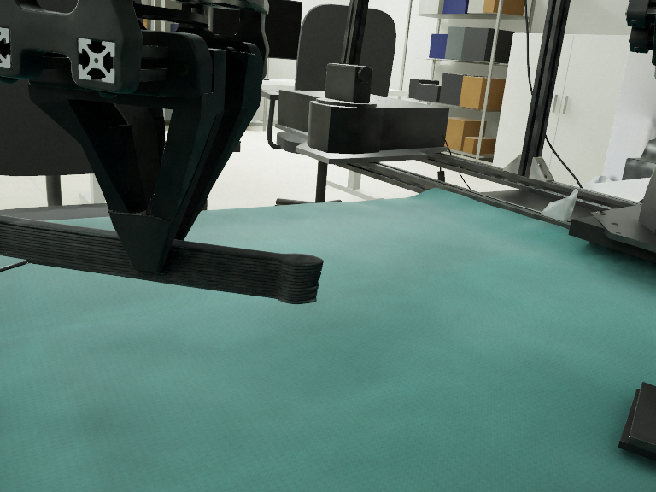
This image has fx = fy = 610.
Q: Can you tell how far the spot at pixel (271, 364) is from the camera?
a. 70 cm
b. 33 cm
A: b
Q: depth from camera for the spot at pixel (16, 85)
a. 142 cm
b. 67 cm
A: a
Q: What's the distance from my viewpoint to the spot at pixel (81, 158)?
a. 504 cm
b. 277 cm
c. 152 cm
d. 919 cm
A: c
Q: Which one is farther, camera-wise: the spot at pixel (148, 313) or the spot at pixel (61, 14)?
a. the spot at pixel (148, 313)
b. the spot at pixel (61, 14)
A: a
